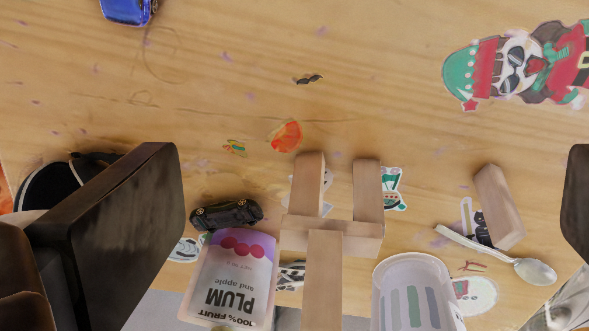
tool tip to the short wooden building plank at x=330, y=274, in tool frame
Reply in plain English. Approximately 0.6 inches to the left, 5.3 inches down and 5.6 inches forward.
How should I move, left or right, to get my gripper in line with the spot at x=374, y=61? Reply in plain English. Looks like right.
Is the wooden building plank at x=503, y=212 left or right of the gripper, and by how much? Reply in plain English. It's 4.8 inches to the right.
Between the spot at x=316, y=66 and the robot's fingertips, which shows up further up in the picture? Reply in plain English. The spot at x=316, y=66 is further up in the picture.
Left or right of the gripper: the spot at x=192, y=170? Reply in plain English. Left, no doubt.
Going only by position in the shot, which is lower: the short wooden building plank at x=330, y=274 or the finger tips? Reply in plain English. In the shot, the short wooden building plank at x=330, y=274 appears lower than the finger tips.
